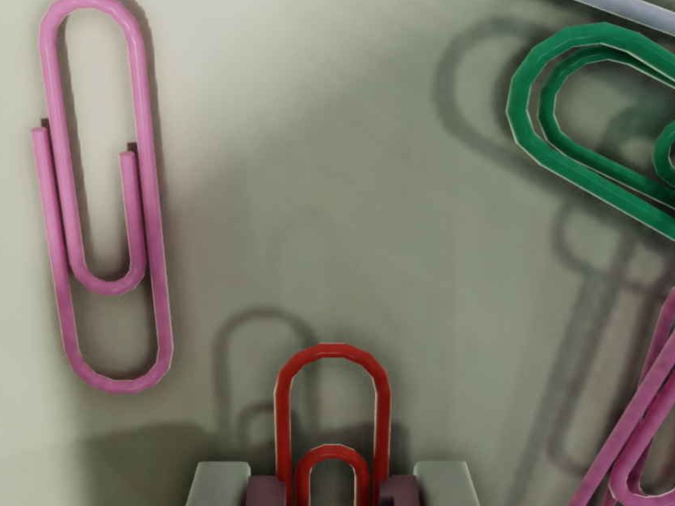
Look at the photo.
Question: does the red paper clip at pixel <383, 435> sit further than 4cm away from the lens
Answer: Yes.

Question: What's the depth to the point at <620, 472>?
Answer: ~8.2cm.

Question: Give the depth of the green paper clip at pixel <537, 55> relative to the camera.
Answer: ~6.5cm.

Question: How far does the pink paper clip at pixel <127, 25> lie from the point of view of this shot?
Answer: ~6.9cm.

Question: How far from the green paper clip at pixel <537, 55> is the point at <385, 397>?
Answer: ~2.8cm.

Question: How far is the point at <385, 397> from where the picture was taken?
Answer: ~7.5cm.

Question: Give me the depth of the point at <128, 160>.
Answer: ~7.3cm.

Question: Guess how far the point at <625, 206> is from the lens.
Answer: ~7.1cm.

